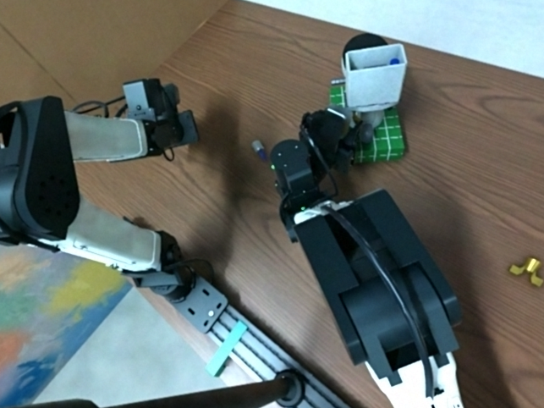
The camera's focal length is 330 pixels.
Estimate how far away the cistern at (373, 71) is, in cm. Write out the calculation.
Physical span ≈ 8.6 cm
Opposite edges: (371, 48), (378, 103)
Span in the image = √((378 - 371)² + (103 - 48)²) = 55 px
Depth = focal length × physical span / span in the image = 330 × 8.6 / 55 = 51.6 cm
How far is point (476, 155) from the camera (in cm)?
64.3
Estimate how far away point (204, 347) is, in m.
0.59
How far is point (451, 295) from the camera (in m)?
0.25
